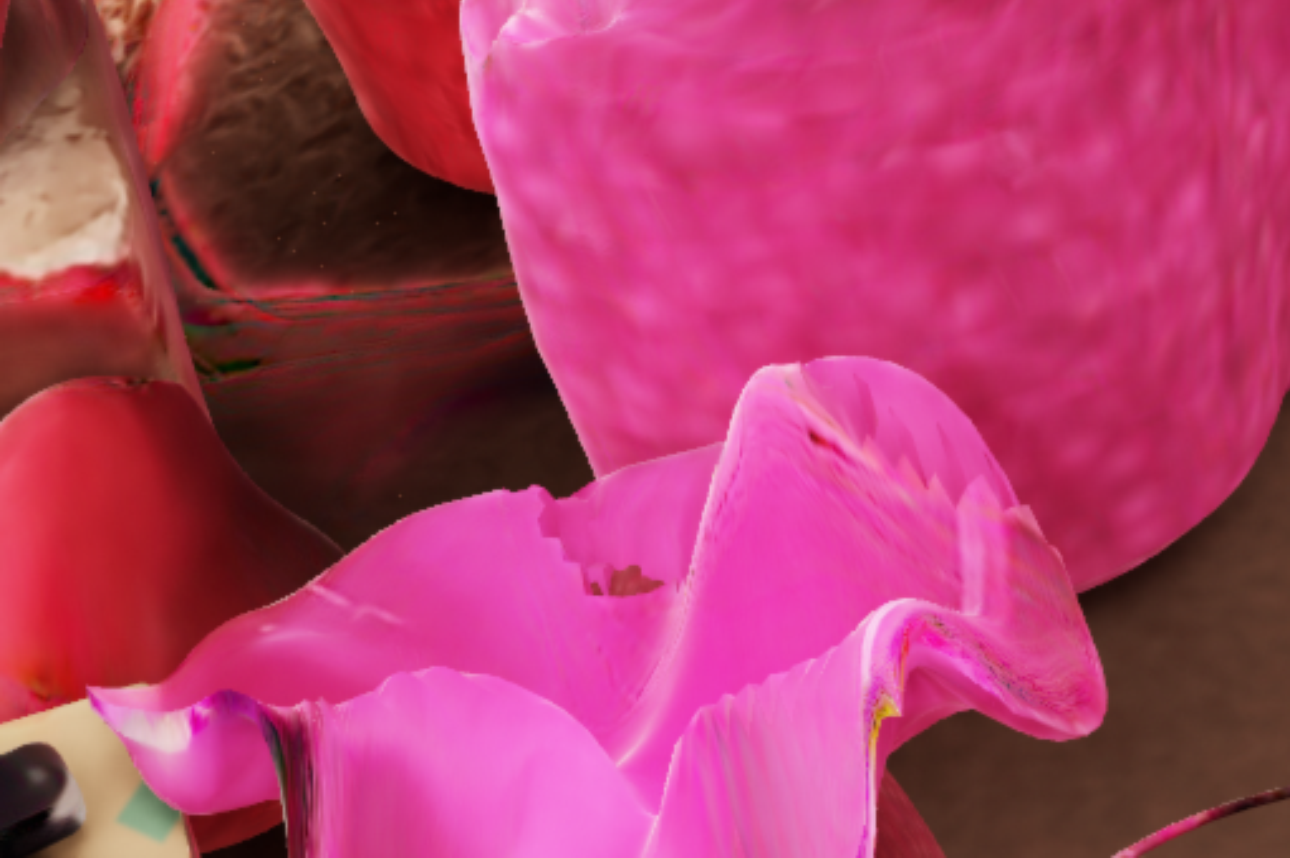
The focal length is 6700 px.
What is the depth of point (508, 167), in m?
2.823
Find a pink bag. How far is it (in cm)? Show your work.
Location: (687, 695)
Edges: (288, 848), (1042, 534)
Apparent size = sqrt((1042 - 288)^2 + (848 - 534)^2) = 817 px
True size ≈ 33.5 cm
Depth = focal length * true size / apparent size = 6700 * 33.5 / 817 = 274.7 cm
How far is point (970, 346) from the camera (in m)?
2.885
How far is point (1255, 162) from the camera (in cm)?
297.5
